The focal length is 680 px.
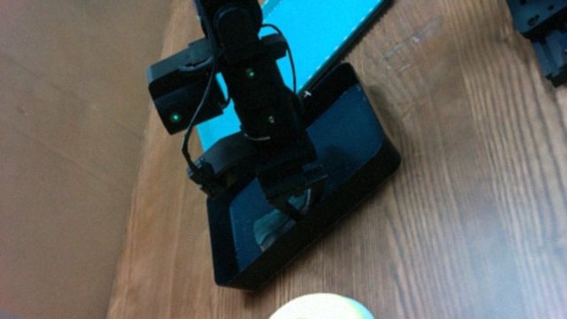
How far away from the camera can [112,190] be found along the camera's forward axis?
1.20 meters

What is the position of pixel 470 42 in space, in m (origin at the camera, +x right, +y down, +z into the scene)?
(0.204, -0.127, 0.743)

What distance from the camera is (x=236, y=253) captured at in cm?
84.8

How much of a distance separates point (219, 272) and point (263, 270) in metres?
0.06

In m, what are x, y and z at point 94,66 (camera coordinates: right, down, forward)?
(-0.369, -0.181, 1.330)

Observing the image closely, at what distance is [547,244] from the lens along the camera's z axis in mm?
546

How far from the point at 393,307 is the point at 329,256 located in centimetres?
12.2

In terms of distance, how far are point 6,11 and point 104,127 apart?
0.887ft

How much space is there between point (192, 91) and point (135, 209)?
0.56 meters

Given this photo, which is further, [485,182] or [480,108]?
[480,108]

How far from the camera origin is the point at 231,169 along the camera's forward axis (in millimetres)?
733

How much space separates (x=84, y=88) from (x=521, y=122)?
0.88m

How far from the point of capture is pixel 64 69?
4.149ft

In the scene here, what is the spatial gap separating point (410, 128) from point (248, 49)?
217 millimetres

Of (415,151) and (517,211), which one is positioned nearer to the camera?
(517,211)

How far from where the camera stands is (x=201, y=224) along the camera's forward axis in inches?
38.58

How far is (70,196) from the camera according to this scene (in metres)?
1.12

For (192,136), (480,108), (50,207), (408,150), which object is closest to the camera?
(480,108)

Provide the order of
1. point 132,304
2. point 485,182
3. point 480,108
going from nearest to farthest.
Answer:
point 485,182, point 480,108, point 132,304

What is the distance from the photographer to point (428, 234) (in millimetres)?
647

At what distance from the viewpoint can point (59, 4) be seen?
4.426 feet

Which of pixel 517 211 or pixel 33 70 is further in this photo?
pixel 33 70

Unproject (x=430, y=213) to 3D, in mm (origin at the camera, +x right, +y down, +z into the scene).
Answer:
(142, 52, 659)
